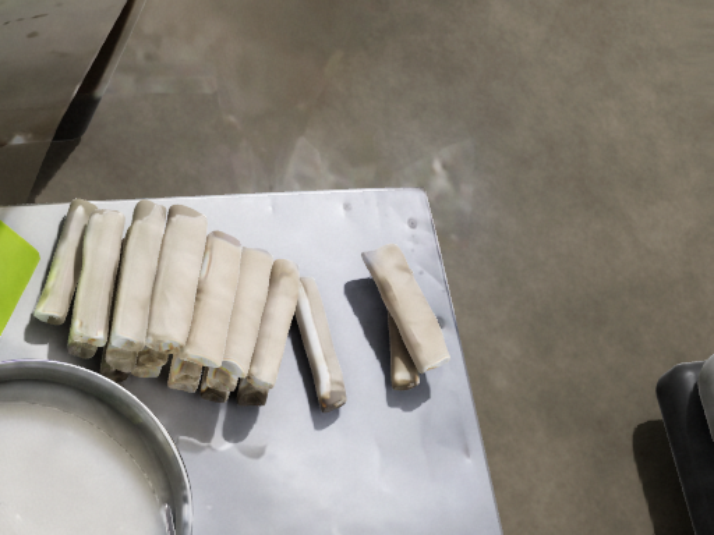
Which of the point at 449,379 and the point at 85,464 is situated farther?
the point at 449,379

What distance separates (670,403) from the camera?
2.11 m

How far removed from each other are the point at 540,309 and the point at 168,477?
101.2cm

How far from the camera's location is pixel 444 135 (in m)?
2.26

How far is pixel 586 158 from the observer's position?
2313 millimetres

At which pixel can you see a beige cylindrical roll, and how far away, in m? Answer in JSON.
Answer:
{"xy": [172, 315], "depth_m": 1.293}

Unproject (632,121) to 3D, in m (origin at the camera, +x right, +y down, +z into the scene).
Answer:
(0.340, -0.180, 2.356)

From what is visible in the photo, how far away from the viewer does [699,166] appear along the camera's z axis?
2.36 meters

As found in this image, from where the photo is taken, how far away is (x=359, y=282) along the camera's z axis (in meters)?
1.42

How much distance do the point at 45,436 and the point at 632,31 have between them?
135.2cm

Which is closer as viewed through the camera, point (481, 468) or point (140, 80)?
point (481, 468)

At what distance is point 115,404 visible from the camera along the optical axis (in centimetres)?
126.3

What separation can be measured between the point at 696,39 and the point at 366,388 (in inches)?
46.91

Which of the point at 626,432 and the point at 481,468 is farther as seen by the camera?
the point at 626,432

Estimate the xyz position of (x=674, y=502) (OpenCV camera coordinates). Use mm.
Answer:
(360, 267, 2169)

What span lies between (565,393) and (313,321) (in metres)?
0.85

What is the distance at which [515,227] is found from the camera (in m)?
2.24

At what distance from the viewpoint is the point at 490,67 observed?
2.32 meters
